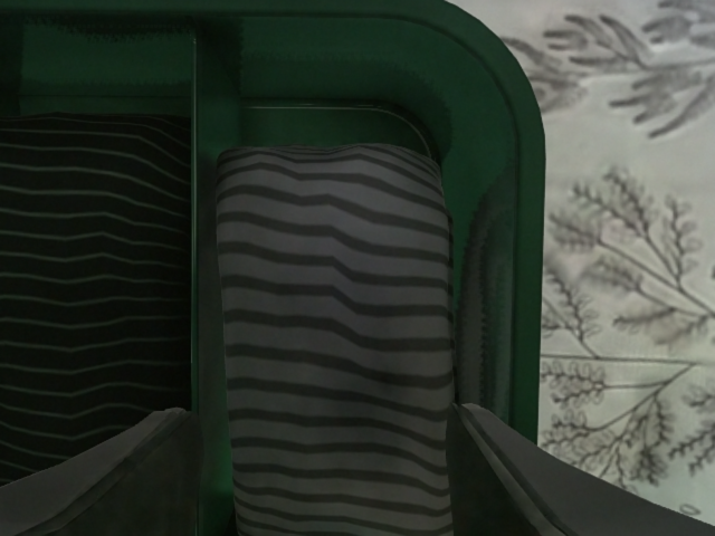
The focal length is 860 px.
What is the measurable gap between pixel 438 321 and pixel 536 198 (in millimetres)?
33

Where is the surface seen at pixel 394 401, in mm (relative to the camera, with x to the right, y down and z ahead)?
(7, 26, 169)

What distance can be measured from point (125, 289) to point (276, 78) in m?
0.067

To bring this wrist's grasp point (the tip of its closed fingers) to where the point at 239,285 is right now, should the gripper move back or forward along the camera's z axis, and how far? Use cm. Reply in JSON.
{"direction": "forward", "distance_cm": 3.0}

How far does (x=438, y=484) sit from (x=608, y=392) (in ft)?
0.290

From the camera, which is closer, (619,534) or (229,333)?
(619,534)

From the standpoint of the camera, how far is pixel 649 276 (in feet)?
0.785

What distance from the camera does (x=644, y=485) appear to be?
0.244 metres

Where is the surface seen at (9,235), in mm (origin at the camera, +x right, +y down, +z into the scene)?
(-71, -7, 176)

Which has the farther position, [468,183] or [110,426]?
[468,183]

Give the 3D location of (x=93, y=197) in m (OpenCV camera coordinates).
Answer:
(-0.054, -0.014, 0.176)

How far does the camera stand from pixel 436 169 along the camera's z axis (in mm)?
185

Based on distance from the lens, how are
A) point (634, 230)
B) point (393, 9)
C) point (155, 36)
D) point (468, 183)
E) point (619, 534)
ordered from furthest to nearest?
point (634, 230) → point (468, 183) → point (155, 36) → point (393, 9) → point (619, 534)

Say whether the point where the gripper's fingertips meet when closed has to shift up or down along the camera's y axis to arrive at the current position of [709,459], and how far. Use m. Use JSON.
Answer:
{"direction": "down", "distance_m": 0.034}

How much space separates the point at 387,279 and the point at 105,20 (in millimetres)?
74

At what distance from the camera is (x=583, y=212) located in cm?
23.8

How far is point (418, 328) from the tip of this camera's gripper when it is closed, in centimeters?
3.9

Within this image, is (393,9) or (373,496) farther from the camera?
(373,496)

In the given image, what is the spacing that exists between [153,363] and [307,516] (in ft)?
0.148

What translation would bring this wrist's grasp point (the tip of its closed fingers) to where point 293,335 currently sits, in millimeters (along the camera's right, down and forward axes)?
(-7, -7, 31)

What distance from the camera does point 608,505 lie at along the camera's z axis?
0.081 m

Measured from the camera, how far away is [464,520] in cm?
12.1

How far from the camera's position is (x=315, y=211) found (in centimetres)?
16.7

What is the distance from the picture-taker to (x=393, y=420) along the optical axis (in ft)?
0.558

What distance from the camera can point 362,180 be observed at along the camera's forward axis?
0.169 metres

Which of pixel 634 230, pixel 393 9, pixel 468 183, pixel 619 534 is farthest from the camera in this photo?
pixel 634 230

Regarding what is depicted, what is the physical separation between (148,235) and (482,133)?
74 millimetres
